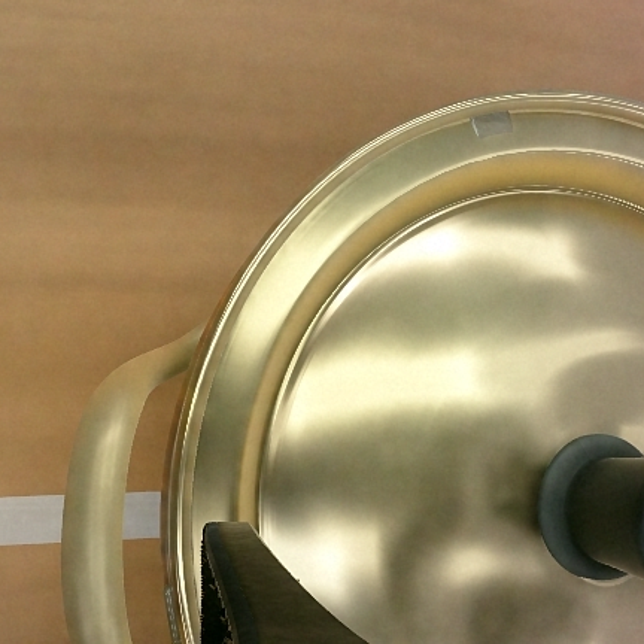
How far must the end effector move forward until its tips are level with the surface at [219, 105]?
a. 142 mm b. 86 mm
a
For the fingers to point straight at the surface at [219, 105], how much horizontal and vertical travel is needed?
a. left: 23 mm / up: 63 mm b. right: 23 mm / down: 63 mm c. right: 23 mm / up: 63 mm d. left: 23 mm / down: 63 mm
c
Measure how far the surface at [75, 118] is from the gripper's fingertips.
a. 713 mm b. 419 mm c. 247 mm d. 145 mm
d
